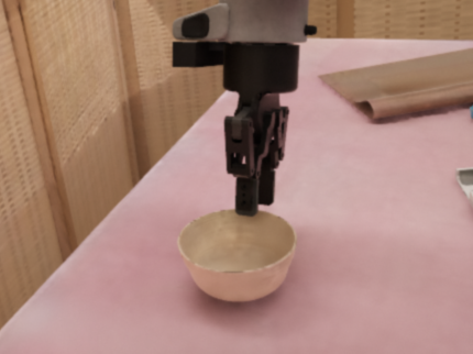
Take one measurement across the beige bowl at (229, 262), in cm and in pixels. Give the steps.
Real span: about 10.5 cm
Edges: (181, 255), (293, 255)
Span in pixels = 293 - 181 = 112 px
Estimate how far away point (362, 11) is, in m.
1.614
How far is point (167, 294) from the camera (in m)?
0.751
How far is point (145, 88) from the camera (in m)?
1.744
